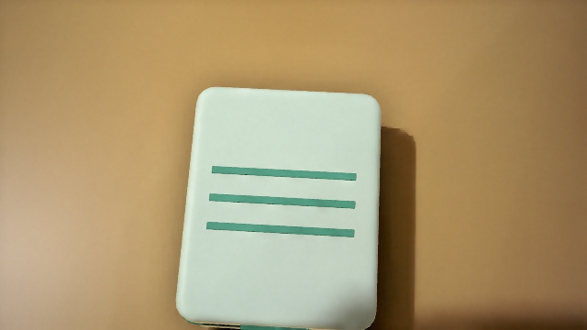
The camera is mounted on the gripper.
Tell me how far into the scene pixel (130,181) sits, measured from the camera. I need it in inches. About 6.6 inches
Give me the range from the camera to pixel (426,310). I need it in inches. About 6.2 inches
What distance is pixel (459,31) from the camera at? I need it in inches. About 7.0 inches
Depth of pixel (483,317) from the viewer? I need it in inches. About 6.2 inches
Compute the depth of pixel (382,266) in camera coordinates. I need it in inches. About 6.3 inches
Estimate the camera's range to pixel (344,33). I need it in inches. About 7.0 inches
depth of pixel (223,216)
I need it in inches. About 5.7 inches
